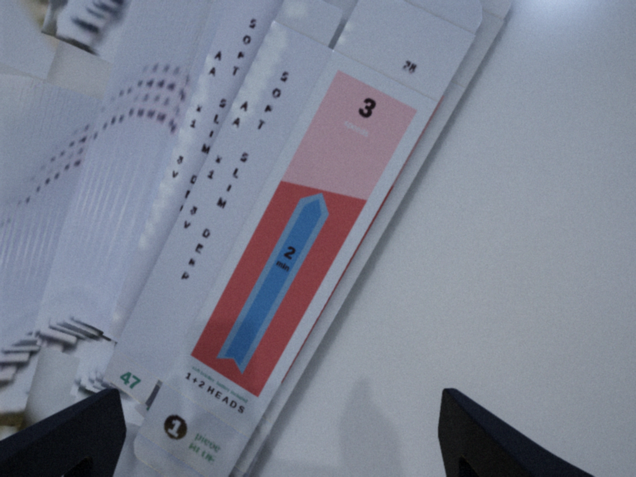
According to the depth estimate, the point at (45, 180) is twenty-nine centimetres from the camera.
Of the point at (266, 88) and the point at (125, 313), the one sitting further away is the point at (125, 313).
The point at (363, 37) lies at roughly seventeen centimetres from the camera.
